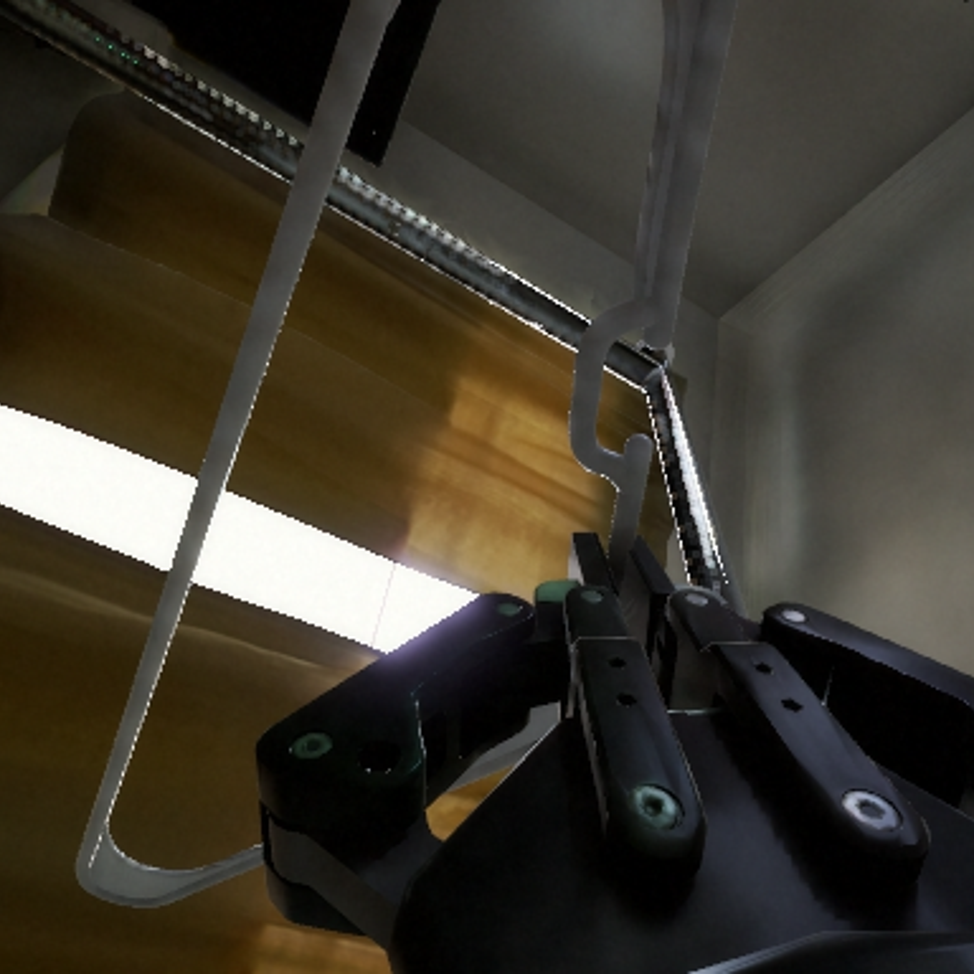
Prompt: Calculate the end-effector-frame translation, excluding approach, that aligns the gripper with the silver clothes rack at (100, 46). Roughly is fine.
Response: Left: 25 centimetres; up: 21 centimetres

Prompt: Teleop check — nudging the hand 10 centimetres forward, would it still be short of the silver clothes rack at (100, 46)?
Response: Yes

